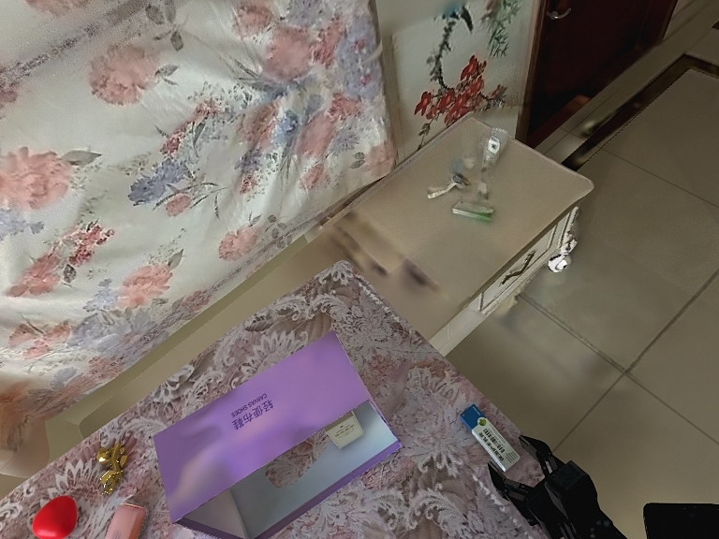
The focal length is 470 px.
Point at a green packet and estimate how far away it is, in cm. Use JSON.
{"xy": [482, 212], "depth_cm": 134.4}
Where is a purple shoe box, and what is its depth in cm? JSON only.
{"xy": [258, 415], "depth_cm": 65.0}
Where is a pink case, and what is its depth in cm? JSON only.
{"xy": [131, 517], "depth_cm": 80.7}
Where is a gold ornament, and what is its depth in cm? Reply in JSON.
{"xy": [108, 475], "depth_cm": 86.3}
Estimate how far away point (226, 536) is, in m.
0.709
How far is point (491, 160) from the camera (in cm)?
144.6
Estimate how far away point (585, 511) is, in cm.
57.7
